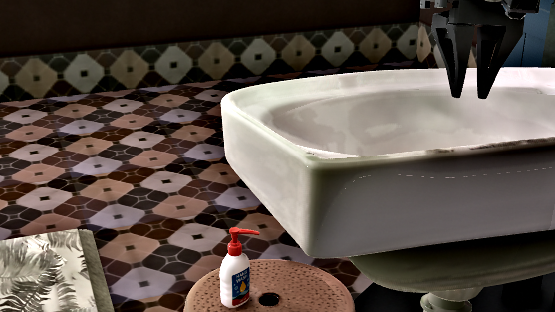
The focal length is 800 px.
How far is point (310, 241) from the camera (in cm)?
59.6
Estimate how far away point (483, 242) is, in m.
0.683
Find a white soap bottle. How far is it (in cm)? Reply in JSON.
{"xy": [233, 267], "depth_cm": 131.0}
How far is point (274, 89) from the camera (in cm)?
82.6
